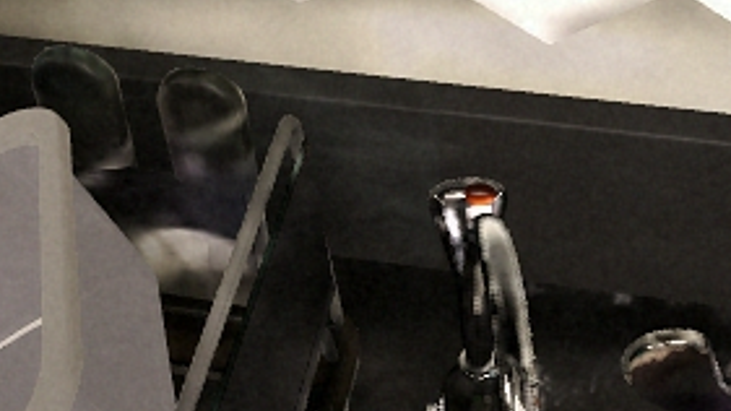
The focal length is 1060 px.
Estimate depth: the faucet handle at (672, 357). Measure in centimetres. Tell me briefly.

Around 30.8 cm.

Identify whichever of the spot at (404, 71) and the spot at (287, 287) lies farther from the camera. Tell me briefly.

The spot at (404, 71) is the farther one.

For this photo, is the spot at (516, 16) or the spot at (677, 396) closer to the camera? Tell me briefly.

Should be the spot at (516, 16).

